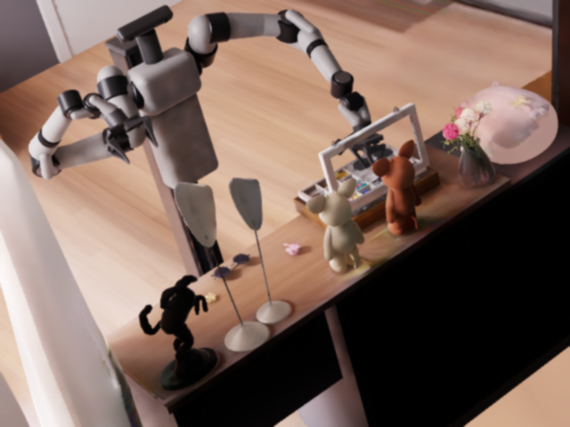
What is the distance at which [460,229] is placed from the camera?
3602 millimetres

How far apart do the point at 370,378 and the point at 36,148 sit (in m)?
1.143

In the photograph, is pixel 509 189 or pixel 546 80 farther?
pixel 546 80

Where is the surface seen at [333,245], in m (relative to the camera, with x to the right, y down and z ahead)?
(0.129, 0.086, 3.403)

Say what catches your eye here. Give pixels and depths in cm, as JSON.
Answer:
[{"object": "decorative ornament", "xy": [194, 214], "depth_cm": 313.0}, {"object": "black sculpture", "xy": [183, 365], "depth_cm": 321.1}]

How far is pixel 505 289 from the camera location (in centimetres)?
380.4

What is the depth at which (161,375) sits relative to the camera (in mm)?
3258

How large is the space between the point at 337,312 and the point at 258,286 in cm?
24.3

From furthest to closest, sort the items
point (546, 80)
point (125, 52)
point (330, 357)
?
1. point (546, 80)
2. point (125, 52)
3. point (330, 357)

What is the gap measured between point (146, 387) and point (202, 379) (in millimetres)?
149

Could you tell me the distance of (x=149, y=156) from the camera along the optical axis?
4.029m

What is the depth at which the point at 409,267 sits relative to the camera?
3529 millimetres

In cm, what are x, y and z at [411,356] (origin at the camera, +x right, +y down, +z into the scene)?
(35.9, 40.7, 365.1)

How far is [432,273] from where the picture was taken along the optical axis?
11.787 feet

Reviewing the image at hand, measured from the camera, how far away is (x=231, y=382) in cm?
333.2

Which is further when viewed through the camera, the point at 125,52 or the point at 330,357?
the point at 125,52

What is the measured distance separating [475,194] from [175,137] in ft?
2.959

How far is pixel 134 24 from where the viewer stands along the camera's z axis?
143.42 inches
